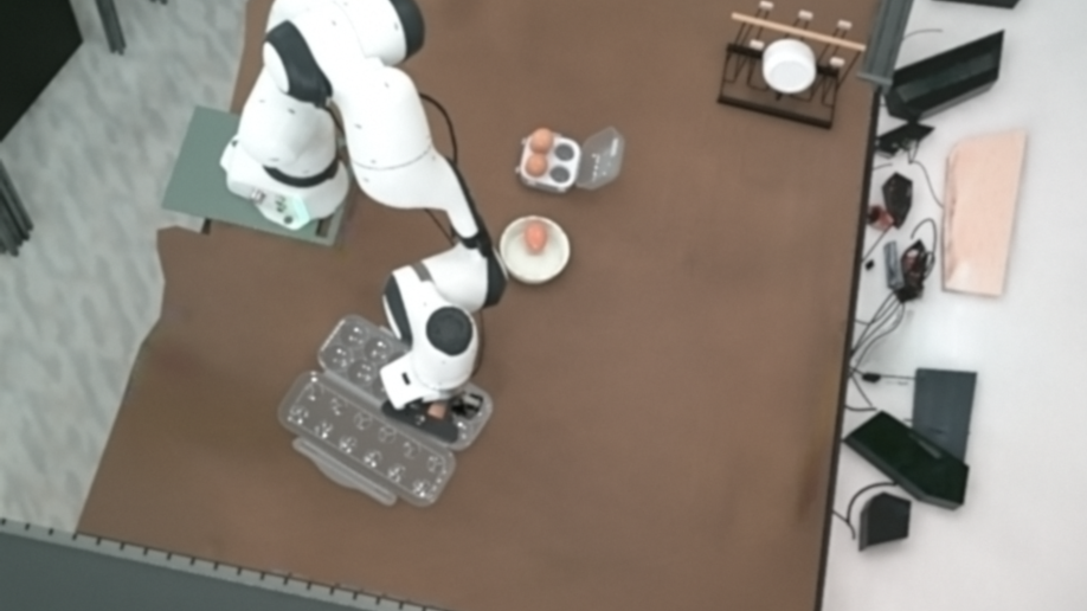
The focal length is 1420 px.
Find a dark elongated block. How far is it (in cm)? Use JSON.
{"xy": [893, 451], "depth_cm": 253.0}
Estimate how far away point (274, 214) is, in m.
2.449
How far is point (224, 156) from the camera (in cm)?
247.7
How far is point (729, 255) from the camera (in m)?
2.568
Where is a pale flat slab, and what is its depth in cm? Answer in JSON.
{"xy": [991, 185], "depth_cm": 281.3}
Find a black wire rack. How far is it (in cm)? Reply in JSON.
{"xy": [732, 47], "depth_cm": 264.9}
